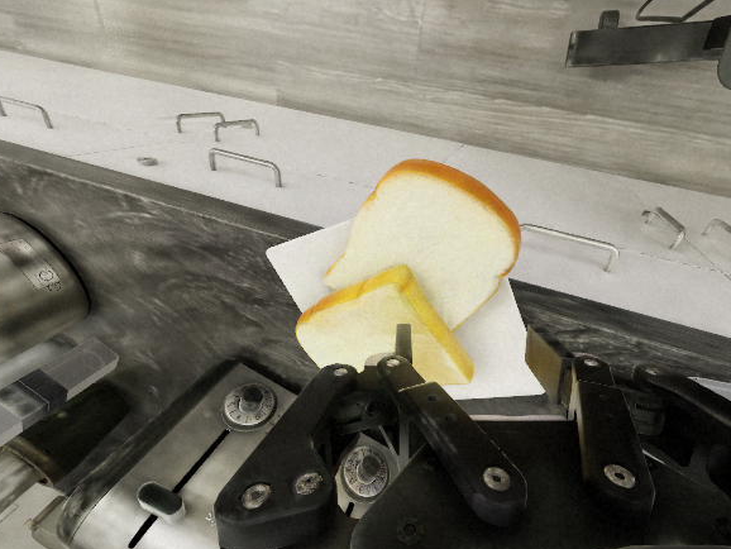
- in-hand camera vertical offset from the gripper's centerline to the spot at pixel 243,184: up 85 mm
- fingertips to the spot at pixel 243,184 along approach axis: 262 mm
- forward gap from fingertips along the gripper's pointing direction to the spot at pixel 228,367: 169 mm
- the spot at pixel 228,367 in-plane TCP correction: left 233 mm and down 117 mm
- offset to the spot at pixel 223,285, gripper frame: left 224 mm, down 20 mm and forward 167 mm
